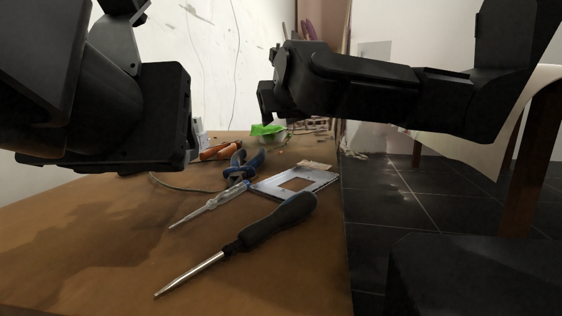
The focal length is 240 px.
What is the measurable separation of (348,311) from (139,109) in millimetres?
181

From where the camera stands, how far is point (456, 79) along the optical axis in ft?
1.083

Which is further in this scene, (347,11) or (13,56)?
(347,11)

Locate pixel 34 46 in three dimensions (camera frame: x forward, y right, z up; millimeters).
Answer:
(80, -82, 37)

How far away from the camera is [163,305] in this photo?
16.4 centimetres

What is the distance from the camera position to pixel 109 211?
0.295m

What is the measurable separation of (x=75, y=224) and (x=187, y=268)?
16.9cm

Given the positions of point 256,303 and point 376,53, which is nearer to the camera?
point 256,303

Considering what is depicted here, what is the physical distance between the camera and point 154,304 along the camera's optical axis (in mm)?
164

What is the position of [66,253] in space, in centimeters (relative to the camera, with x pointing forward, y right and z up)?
(22.0, -19.5, -8.7)

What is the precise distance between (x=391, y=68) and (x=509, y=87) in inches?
6.88

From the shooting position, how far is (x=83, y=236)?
245 millimetres

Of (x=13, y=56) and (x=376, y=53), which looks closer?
(x=13, y=56)

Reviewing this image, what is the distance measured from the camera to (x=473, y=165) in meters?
0.545

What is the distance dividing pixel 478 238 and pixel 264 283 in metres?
0.602

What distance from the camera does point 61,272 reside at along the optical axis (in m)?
0.196

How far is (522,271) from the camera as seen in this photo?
45.5 centimetres
